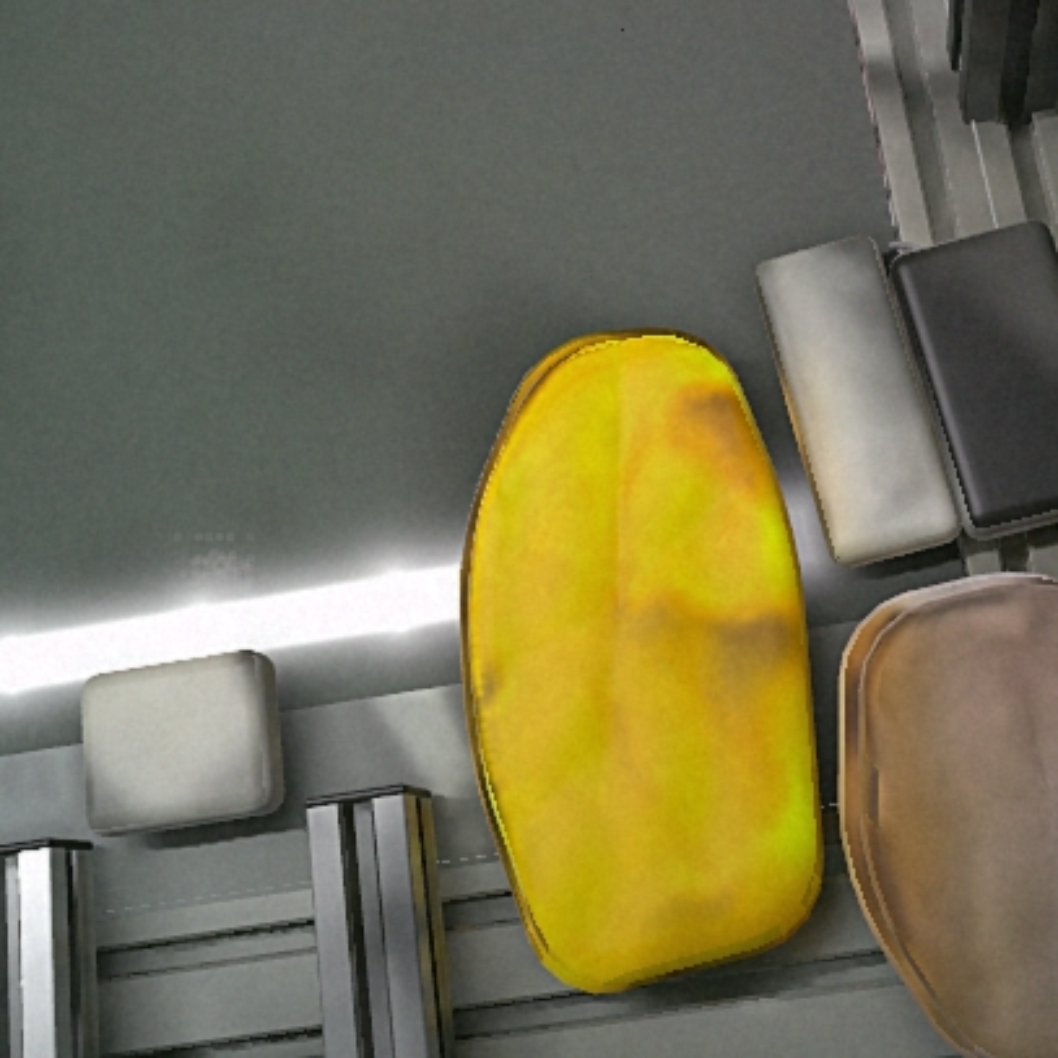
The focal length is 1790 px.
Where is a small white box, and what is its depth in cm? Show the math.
Pixel: (170, 729)
Edge pixels: (83, 758), (280, 728)
Size in pixels = sqrt((280 - 83)^2 + (758 - 728)^2) = 199 px
Physical size: about 5.9 cm
Depth = focal length * physical size / size in pixels = 1790 * 5.9 / 199 = 53.1 cm
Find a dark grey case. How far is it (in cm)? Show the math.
Pixel: (983, 313)
Edge pixels: (968, 237), (1054, 522)
Size in pixels = sqrt((1054 - 968)^2 + (522 - 237)^2) = 298 px
Physical size: about 8.9 cm
Depth = focal length * physical size / size in pixels = 1790 * 8.9 / 298 = 53.5 cm
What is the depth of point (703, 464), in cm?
52.7
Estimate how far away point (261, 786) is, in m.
0.523
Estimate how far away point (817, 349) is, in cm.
53.9
